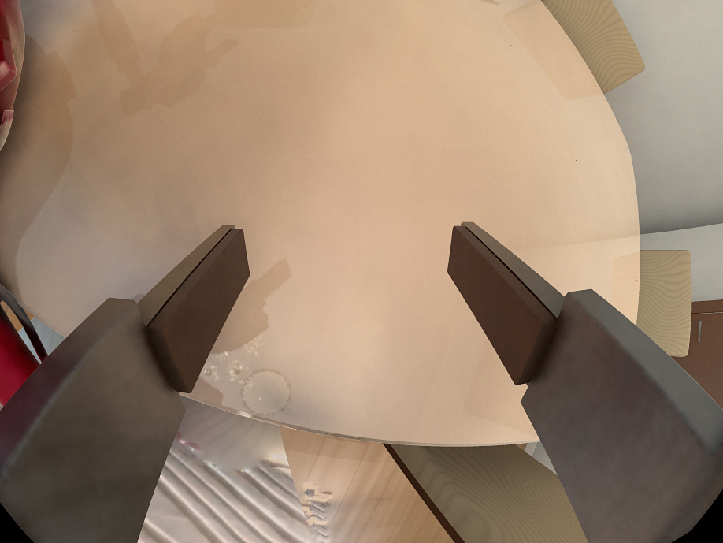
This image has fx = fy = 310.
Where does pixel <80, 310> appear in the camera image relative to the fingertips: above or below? below
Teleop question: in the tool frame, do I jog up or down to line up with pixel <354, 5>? up
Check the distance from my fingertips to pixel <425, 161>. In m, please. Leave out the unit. 0.15
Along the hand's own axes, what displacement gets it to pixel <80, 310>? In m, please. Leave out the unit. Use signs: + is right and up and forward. -0.13, -0.03, +0.01
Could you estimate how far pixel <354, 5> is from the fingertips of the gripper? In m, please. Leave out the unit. 0.23
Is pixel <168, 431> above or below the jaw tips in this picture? below
